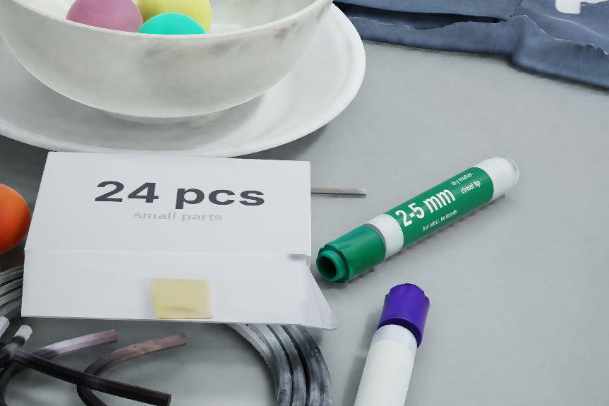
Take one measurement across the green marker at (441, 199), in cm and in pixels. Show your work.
True size ≈ 1.8 cm
Opposite edges: (434, 186), (453, 221)
Size in the image = √((453 − 434)² + (221 − 186)²) = 40 px
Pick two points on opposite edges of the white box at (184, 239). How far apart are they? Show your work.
True size ≈ 11.6 cm
Opposite edges: (28, 232), (311, 245)
Size in the image = √((311 − 28)² + (245 − 232)²) = 283 px
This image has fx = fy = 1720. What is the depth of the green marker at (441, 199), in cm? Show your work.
Distance = focal length × true size ÷ size in the image = 1720 × 1.8 ÷ 40 = 77.4 cm
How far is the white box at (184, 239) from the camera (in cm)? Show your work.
Distance = focal length × true size ÷ size in the image = 1720 × 11.6 ÷ 283 = 70.5 cm
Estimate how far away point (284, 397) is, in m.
0.662
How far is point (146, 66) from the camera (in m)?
0.769
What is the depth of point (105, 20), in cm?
83.6
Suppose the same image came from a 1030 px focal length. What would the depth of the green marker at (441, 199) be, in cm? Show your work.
Distance = focal length × true size ÷ size in the image = 1030 × 1.8 ÷ 40 = 46.4 cm
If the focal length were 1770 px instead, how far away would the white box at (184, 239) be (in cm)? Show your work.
Distance = focal length × true size ÷ size in the image = 1770 × 11.6 ÷ 283 = 72.6 cm
